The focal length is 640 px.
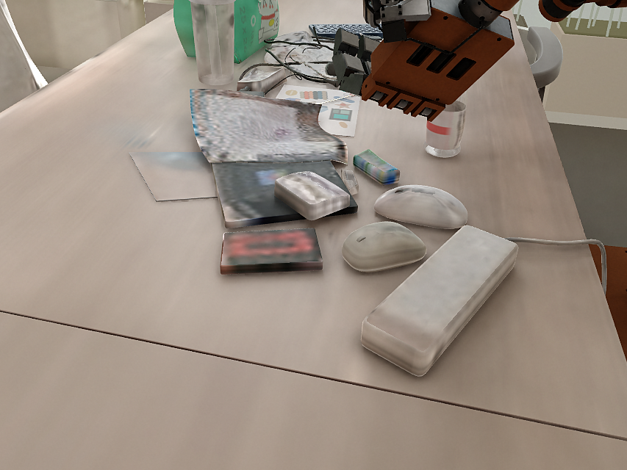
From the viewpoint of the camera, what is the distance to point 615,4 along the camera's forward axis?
1.26m

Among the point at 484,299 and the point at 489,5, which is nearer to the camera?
the point at 489,5

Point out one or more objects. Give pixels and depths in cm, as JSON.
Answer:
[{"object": "white mouse", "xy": [409, 209], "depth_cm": 87.7}, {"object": "grey mouse", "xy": [380, 254], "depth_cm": 77.6}, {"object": "long white block", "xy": [415, 318], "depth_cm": 66.8}, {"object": "small multicoloured block", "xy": [389, 172], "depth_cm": 97.4}, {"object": "crinkled rectangular sheet", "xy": [248, 141], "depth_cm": 105.2}]

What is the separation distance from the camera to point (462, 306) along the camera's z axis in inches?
27.02

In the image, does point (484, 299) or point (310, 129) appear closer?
point (484, 299)

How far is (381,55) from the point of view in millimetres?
749

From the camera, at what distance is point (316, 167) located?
3.284 ft

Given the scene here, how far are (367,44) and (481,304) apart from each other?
407mm

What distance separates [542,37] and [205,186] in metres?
1.30

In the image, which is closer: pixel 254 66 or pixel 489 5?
pixel 489 5

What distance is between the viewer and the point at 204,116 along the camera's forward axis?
109.0 centimetres

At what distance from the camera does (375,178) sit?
0.99 meters

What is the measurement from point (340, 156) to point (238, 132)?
0.17 metres

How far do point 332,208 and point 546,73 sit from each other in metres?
1.00

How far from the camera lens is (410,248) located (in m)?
0.79

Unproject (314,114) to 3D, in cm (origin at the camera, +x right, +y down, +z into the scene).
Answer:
(0.1, -21.8, 116.9)

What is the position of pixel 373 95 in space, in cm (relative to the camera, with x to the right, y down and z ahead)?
(7.4, -17.1, 78.7)

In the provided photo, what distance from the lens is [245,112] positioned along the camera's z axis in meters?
1.11
